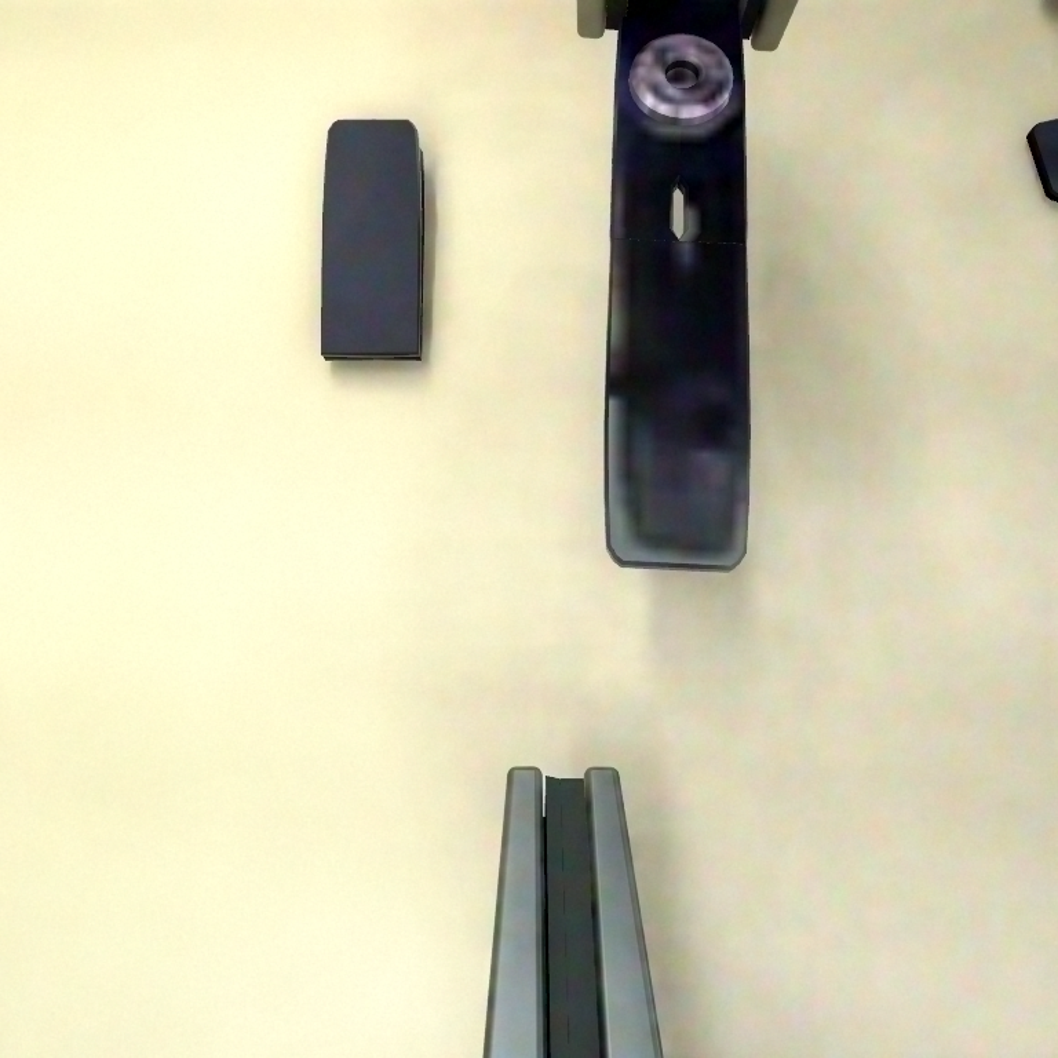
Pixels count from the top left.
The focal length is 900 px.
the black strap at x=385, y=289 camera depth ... 0.175 m
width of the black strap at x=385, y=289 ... 0.020 m
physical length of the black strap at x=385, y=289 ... 0.048 m
